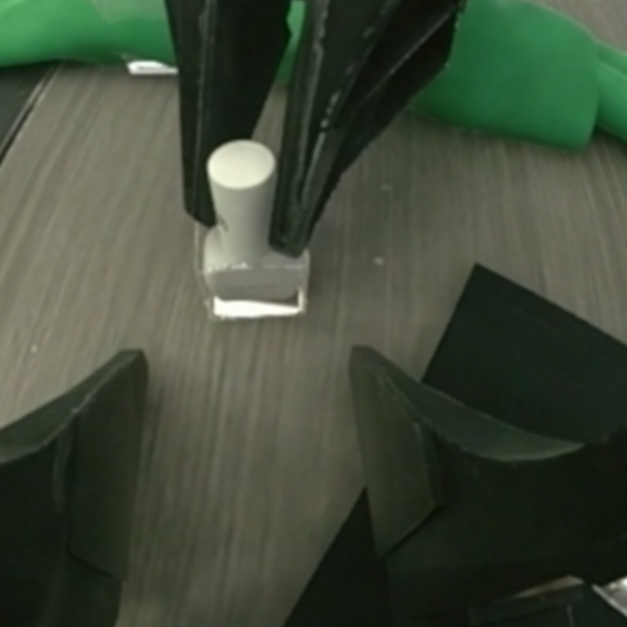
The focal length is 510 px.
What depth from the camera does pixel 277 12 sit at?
0.125 meters

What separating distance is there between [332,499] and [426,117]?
0.165 metres

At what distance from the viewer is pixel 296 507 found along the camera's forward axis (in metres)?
0.141

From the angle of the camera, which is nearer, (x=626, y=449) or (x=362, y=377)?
(x=626, y=449)

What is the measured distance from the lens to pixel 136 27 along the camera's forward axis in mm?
192

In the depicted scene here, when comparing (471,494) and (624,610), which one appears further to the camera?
(624,610)

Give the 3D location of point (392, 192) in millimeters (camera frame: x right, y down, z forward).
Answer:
(31, -46, 193)

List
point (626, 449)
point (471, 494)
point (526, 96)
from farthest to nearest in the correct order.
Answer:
point (526, 96), point (471, 494), point (626, 449)

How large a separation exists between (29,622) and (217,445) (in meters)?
0.092

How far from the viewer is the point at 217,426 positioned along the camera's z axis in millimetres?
151

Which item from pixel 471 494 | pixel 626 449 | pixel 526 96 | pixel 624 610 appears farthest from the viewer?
pixel 526 96

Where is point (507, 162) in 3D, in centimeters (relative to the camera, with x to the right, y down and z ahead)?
(8.4, -6.4, 20.4)

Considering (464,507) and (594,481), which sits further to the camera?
(464,507)

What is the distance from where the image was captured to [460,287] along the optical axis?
0.176 m

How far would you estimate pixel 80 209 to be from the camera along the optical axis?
0.614 ft

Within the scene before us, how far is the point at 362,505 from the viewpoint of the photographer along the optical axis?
0.138 m

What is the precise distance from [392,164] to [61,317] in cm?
14.0

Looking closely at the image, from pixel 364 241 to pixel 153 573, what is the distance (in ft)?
0.428

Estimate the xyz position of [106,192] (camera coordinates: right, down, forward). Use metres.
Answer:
(-0.082, -0.050, 0.191)

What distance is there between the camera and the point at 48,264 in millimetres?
175

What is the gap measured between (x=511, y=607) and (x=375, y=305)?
4.48 inches

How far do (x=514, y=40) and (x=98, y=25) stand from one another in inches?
7.25

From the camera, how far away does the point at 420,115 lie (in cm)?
21.5
